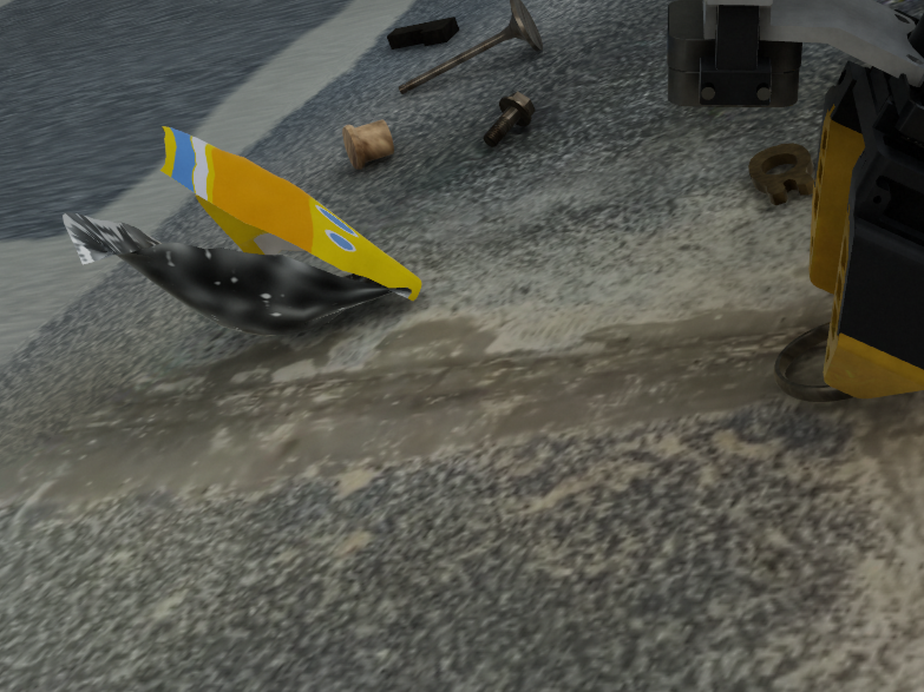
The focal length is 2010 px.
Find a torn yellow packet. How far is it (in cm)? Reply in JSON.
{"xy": [224, 278], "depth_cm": 83.3}
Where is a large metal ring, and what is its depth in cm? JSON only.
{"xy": [826, 396], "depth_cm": 66.8}
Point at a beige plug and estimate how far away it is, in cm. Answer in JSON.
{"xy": [359, 147], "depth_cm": 104.6}
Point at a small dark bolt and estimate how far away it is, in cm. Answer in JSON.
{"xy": [522, 109], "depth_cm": 101.4}
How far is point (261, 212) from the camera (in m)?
0.839
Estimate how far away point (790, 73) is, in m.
0.632
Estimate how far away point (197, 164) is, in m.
0.827
